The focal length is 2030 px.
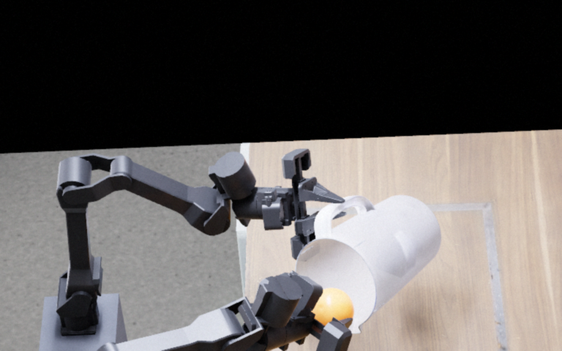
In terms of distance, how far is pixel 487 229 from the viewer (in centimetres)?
384.4

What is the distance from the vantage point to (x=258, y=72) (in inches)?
71.44

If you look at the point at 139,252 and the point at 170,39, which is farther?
the point at 139,252

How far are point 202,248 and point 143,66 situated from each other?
3.23 m

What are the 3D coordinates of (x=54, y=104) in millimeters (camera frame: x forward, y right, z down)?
(1808, -202, -64)

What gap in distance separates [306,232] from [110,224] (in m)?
1.74

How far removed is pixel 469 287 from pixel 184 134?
1996 millimetres

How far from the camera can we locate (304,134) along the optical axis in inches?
71.29

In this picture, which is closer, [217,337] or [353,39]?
[353,39]

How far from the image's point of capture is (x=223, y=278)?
4977mm

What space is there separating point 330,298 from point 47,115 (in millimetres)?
1580

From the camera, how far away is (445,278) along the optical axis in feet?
12.35

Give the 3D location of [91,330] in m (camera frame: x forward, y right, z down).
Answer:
(3.719, -0.347, 0.285)

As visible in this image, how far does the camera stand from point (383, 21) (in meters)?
1.85

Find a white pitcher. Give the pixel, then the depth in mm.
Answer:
(377,232), 3437 mm

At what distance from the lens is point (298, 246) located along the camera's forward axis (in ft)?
11.37

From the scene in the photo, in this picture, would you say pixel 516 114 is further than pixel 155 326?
No

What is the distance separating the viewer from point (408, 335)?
3.67 metres
